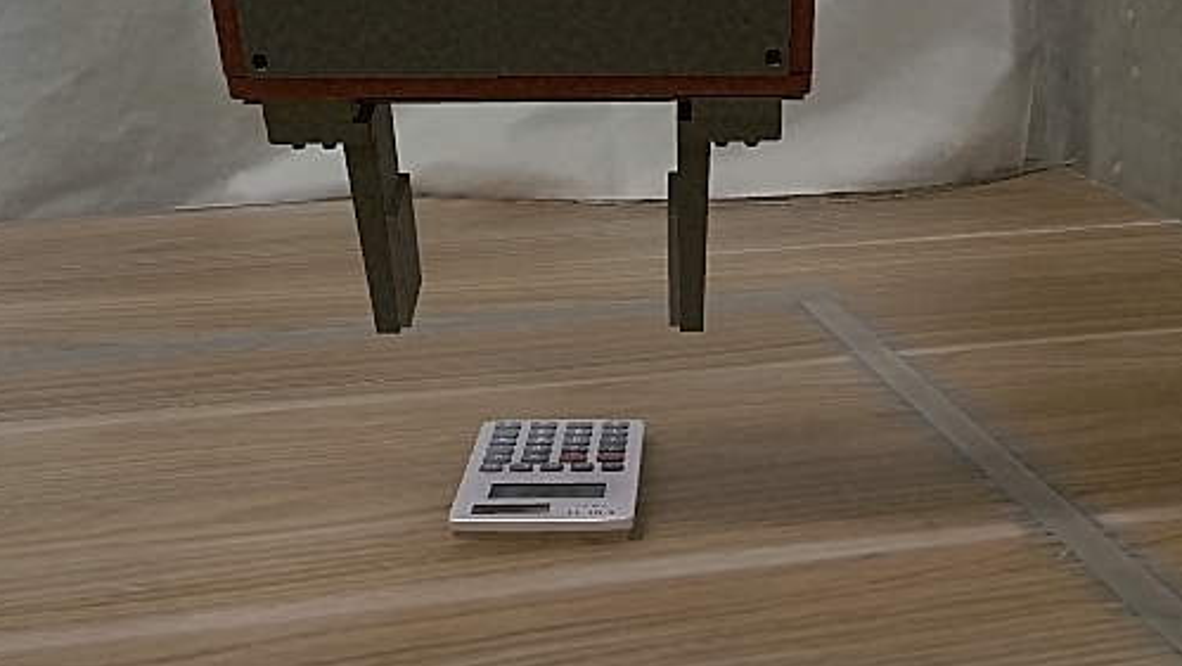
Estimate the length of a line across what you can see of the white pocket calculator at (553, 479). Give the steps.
Actual size ≈ 5.5 cm
Edge pixels: (462, 479), (637, 479)
Apparent size = 637 - 462 = 175 px
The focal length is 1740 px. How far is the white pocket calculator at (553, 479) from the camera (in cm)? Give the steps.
Distance = focal length * actual size / apparent size = 1740 * 5.5 / 175 = 54.7 cm
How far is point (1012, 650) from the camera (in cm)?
44.8
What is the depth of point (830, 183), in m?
0.939
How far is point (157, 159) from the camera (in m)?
0.937
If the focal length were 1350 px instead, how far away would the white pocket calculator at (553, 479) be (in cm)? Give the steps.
Distance = focal length * actual size / apparent size = 1350 * 5.5 / 175 = 42.4 cm
